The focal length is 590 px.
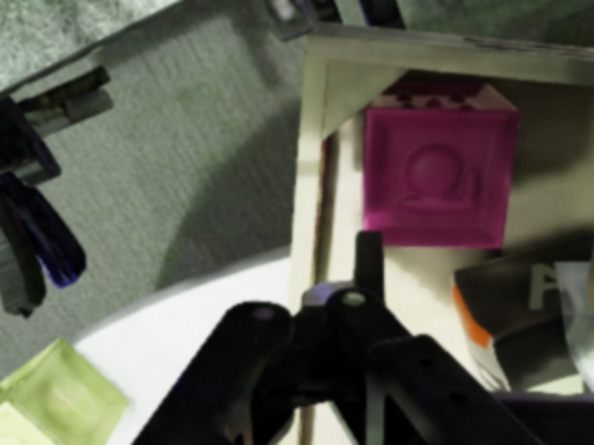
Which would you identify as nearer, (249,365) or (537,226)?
(249,365)

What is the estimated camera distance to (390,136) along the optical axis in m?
0.210

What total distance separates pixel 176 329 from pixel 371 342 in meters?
0.229

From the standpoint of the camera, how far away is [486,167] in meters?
0.211

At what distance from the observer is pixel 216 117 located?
1.028 metres

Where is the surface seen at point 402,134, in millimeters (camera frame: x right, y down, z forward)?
(38, -32, 210)

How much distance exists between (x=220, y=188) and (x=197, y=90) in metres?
0.178

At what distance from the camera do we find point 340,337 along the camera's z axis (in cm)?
11.4

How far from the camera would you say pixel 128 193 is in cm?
110.1

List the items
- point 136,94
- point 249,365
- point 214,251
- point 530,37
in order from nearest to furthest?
point 249,365 → point 530,37 → point 136,94 → point 214,251

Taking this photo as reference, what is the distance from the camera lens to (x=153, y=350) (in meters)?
0.325

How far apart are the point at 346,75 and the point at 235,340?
126 millimetres

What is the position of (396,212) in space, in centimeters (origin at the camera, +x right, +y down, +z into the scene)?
(3.8, -0.4, 22.2)

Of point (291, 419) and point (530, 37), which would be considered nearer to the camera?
point (291, 419)

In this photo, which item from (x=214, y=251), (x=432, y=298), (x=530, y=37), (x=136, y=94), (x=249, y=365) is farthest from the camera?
(x=214, y=251)

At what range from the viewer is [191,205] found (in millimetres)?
1098

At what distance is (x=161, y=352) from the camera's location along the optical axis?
0.325 metres

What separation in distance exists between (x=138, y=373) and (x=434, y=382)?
27.3cm

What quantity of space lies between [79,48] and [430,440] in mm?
208

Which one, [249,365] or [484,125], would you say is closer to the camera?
[249,365]

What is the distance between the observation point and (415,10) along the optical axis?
92.5 cm

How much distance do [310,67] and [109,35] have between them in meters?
0.083

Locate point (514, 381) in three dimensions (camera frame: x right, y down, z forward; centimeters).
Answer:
(8.0, 5.8, 21.0)
